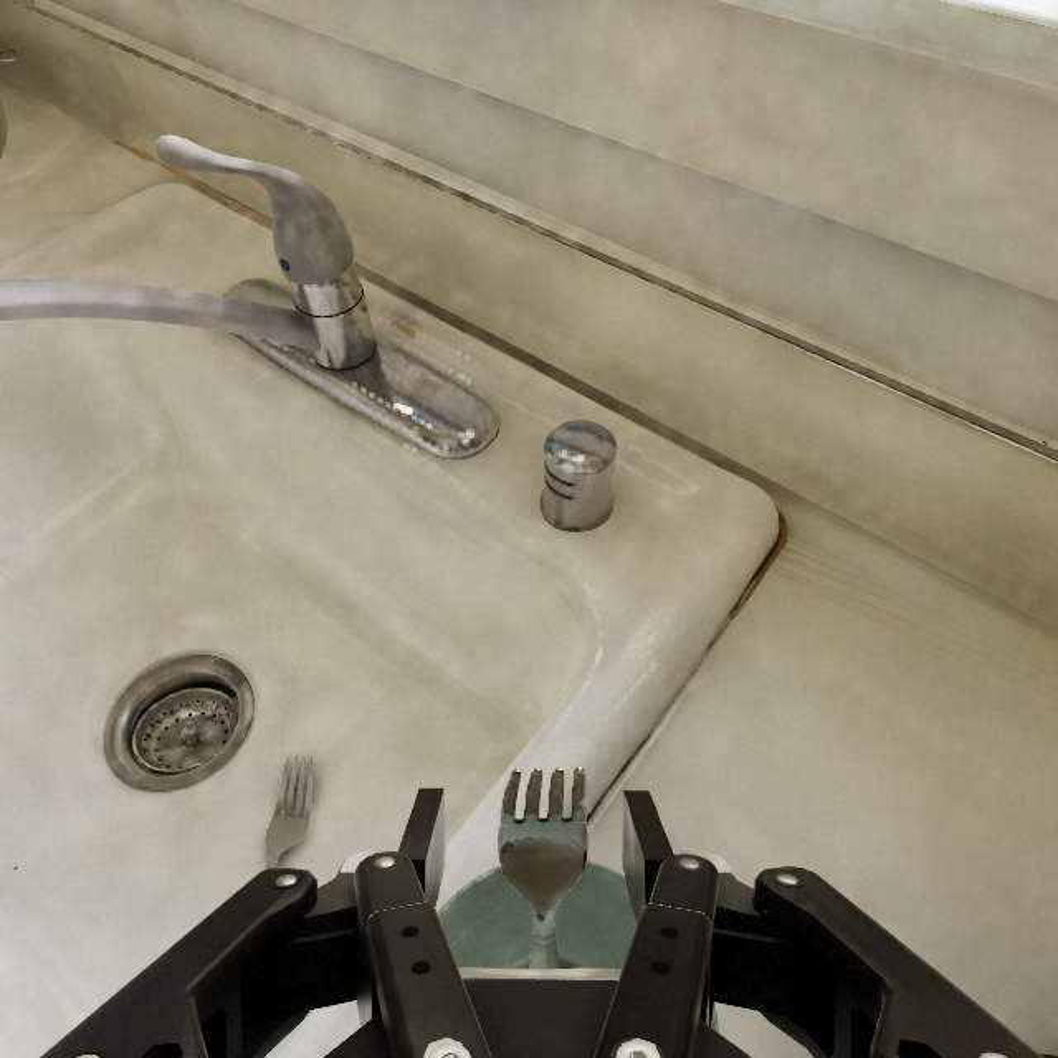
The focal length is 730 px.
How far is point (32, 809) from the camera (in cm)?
53.2
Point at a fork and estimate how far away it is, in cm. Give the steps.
Pixel: (528, 858)
Edges: (501, 868), (584, 868)
Size in pixels = 584 - 501 = 83 px
Actual size ≈ 2.5 cm
Distance from the camera = focal length × actual size / size in pixels = 730 × 2.5 / 83 = 22.0 cm
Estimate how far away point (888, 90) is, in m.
0.30
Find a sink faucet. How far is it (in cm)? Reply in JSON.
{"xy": [440, 419], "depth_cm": 47.3}
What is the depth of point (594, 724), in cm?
35.7
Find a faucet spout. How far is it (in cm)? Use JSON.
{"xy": [81, 305], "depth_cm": 36.8}
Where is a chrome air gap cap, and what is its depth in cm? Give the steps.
Pixel: (576, 453)
Edges: (576, 532), (580, 420)
Size in pixels = √((580 - 576)² + (532 - 420)²) = 112 px
Actual size ≈ 6.7 cm
Distance from the camera = focal length × actual size / size in pixels = 730 × 6.7 / 112 = 43.7 cm
